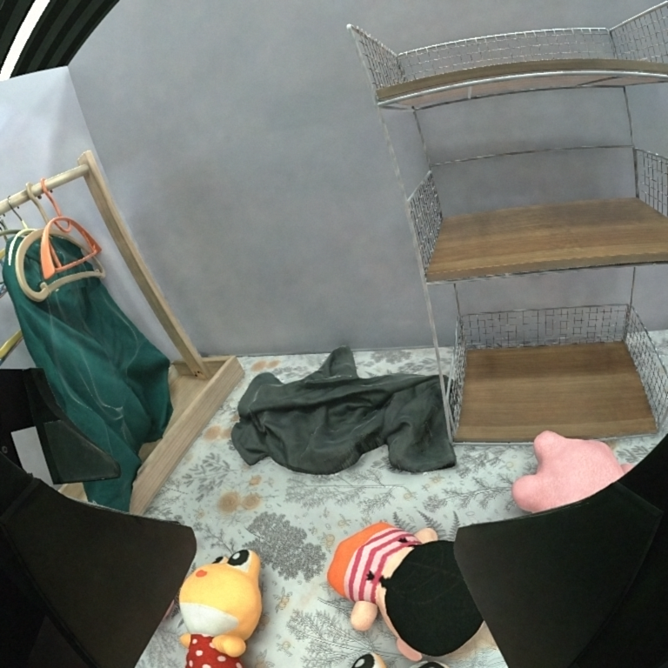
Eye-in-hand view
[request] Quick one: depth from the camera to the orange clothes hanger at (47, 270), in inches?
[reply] That's 13.7 inches.
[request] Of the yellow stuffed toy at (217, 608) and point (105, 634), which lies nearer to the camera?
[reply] That's point (105, 634).
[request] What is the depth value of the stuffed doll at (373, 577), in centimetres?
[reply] Around 24.8 centimetres.
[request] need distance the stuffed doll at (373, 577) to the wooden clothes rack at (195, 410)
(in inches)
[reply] Close to 18.8 inches.
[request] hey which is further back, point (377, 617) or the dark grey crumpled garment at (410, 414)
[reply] The dark grey crumpled garment at (410, 414) is deeper.
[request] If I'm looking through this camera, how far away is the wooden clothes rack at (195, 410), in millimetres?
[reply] About 608 millimetres.
